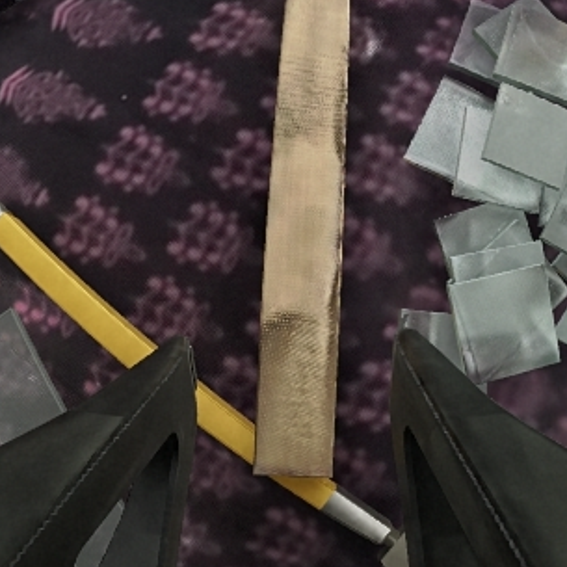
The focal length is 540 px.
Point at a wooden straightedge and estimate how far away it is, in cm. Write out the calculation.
Position in the image: (294, 274)
Opposite edges: (271, 158), (345, 161)
Size in the image = √((345 − 271)² + (161 − 158)²) = 74 px
True size ≈ 1.9 cm
Distance from the camera = focal length × true size ÷ size in the image = 540 × 1.9 ÷ 74 = 13.9 cm
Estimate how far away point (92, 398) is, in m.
0.066
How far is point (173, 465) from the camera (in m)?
0.081
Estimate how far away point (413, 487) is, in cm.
7.8
